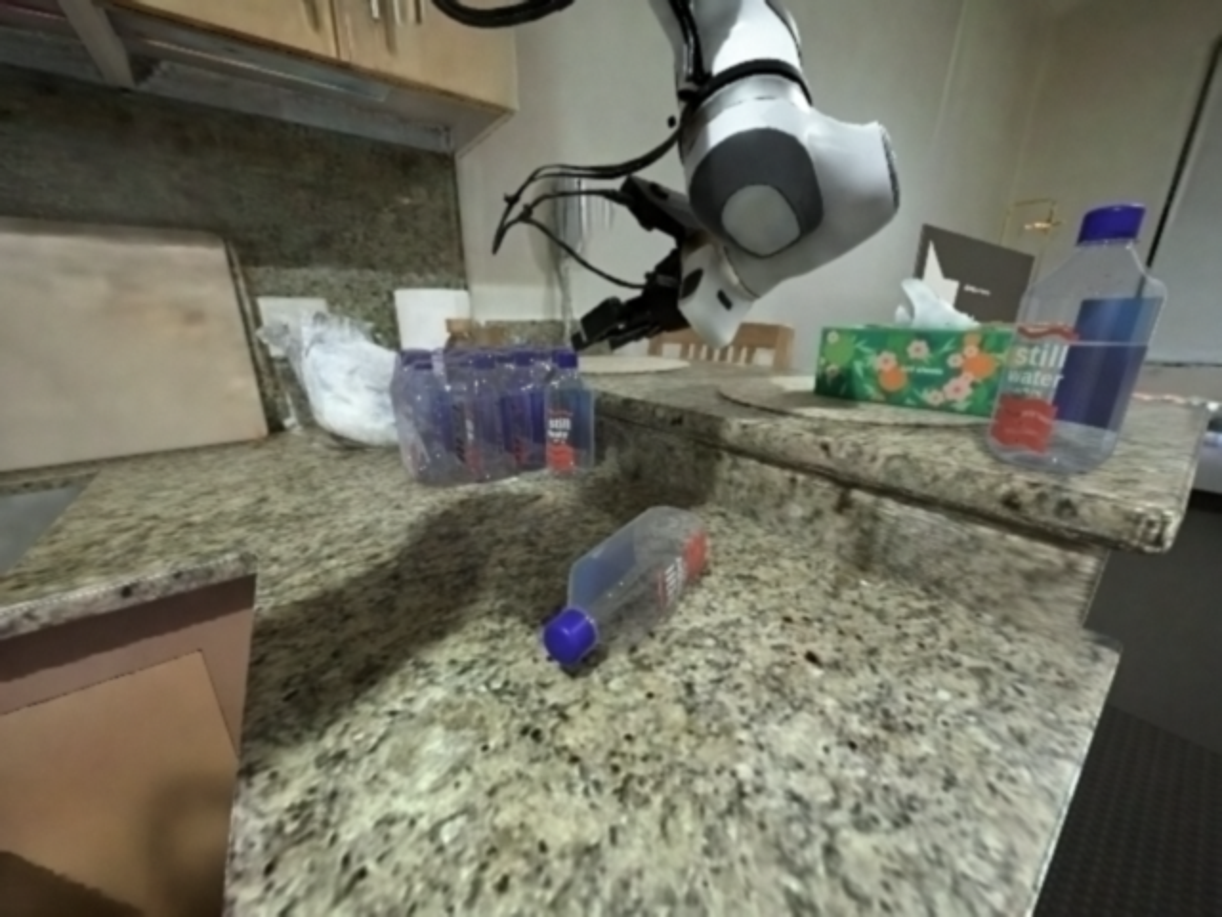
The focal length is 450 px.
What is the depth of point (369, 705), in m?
0.28
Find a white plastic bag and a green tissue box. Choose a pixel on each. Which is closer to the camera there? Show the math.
White plastic bag: pixel (337, 371), depth ≈ 75.2 cm
Green tissue box: pixel (875, 371), depth ≈ 56.8 cm
Compare the depths: 56.8 < 75.2
Closer to the camera: green tissue box
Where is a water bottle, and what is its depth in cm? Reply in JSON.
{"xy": [1095, 319], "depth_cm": 29.8}
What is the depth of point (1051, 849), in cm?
20.3
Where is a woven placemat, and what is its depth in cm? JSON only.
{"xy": [772, 392], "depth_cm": 65.3}
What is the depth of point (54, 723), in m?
0.42
